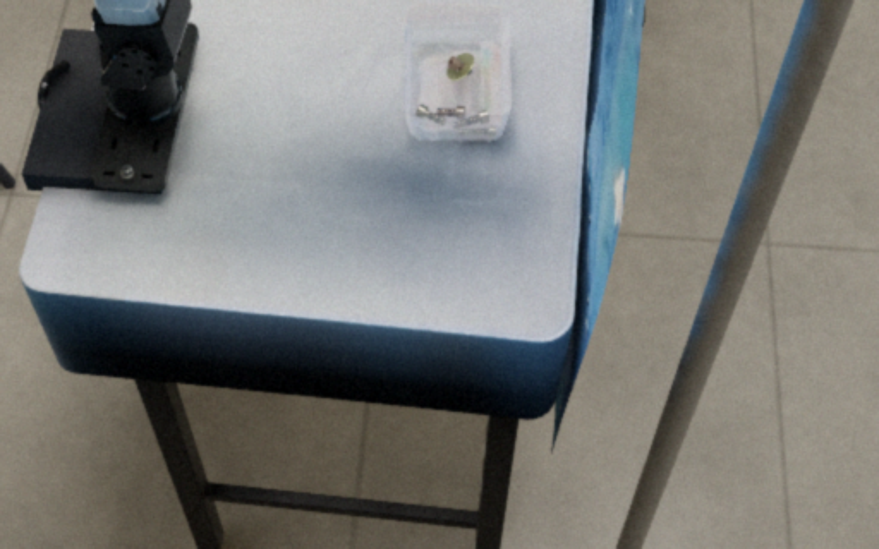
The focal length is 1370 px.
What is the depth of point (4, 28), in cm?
236.4
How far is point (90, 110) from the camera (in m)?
1.308
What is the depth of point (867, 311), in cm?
208.7
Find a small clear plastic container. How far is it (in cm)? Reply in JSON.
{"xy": [460, 35], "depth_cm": 137.4}
